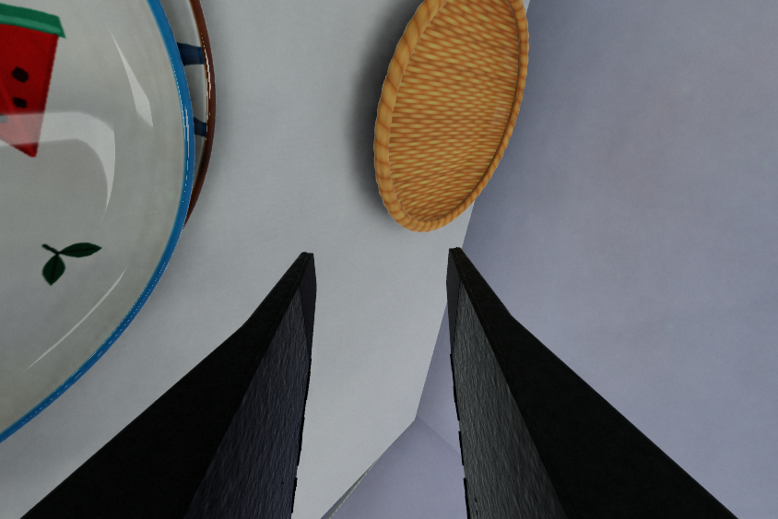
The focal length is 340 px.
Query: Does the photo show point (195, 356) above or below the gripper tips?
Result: Below.
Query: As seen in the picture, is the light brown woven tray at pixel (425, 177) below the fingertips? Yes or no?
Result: No.
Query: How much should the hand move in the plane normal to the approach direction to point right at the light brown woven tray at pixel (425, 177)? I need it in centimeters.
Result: Right 3.0 centimeters, down 2.2 centimeters.
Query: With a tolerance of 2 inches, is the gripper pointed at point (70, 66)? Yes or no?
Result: No.
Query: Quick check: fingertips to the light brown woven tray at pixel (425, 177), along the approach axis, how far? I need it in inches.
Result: 7.0 inches.
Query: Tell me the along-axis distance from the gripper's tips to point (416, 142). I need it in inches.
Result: 6.4 inches.
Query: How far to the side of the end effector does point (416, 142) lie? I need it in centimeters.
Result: Right 2.1 centimeters.
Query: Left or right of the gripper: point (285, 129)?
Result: Left.
